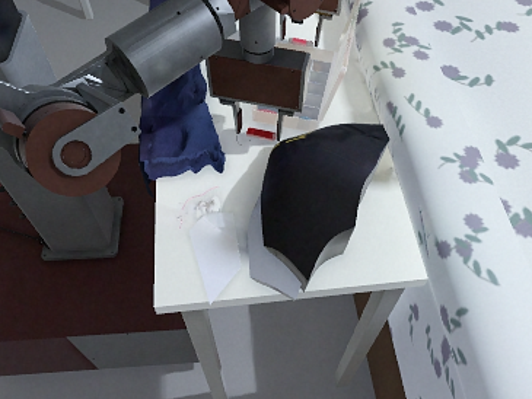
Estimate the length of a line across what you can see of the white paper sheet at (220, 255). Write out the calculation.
Actual size ≈ 6.2 cm
Edge pixels: (196, 260), (238, 253)
Size in pixels = sqrt((238 - 196)^2 + (260 - 253)^2) = 43 px
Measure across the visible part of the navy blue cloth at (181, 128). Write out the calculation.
Actual size ≈ 13.3 cm
Edge pixels: (138, 140), (212, 121)
Size in pixels = sqrt((212 - 138)^2 + (140 - 121)^2) = 76 px
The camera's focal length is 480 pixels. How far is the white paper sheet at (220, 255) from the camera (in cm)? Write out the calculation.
Distance from the camera = focal length * actual size / size in pixels = 480 * 6.2 / 43 = 69.2 cm
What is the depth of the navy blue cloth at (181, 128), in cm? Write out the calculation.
Distance from the camera = focal length * actual size / size in pixels = 480 * 13.3 / 76 = 84.0 cm
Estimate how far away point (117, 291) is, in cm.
114.6
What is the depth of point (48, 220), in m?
1.068
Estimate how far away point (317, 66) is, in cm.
94.7
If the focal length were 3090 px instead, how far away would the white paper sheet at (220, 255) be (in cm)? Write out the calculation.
Distance from the camera = focal length * actual size / size in pixels = 3090 * 6.2 / 43 = 445.5 cm
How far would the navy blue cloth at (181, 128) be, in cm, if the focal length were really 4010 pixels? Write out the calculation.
Distance from the camera = focal length * actual size / size in pixels = 4010 * 13.3 / 76 = 701.8 cm
